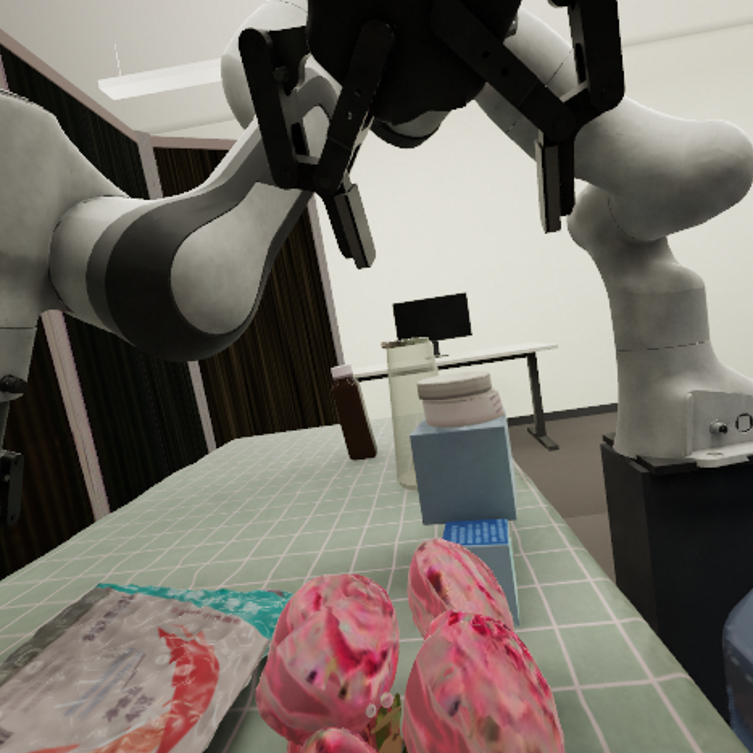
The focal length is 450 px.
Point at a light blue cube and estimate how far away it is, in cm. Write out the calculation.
Pixel: (449, 468)
Opposite edges: (416, 473), (512, 465)
Size in pixels = sqrt((512 - 416)^2 + (473 - 465)^2) = 96 px
Real size ≈ 7.3 cm
Depth = focal length * real size / size in pixels = 450 * 7.3 / 96 = 34.2 cm
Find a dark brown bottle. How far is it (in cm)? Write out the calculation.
Pixel: (344, 399)
Opposite edges: (343, 379), (365, 459)
Size in pixels = sqrt((365 - 343)^2 + (459 - 379)^2) = 83 px
Real size ≈ 14.7 cm
Depth = focal length * real size / size in pixels = 450 * 14.7 / 83 = 79.7 cm
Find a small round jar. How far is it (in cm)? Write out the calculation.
Pixel: (490, 400)
Opposite edges: (424, 417), (501, 403)
Size in pixels = sqrt((501 - 424)^2 + (417 - 403)^2) = 78 px
Real size ≈ 6.2 cm
Depth = focal length * real size / size in pixels = 450 * 6.2 / 78 = 35.8 cm
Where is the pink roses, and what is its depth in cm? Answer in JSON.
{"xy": [347, 716], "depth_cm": 17.0}
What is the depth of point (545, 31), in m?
0.49
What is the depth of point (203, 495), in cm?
72.6
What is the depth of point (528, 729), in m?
0.15
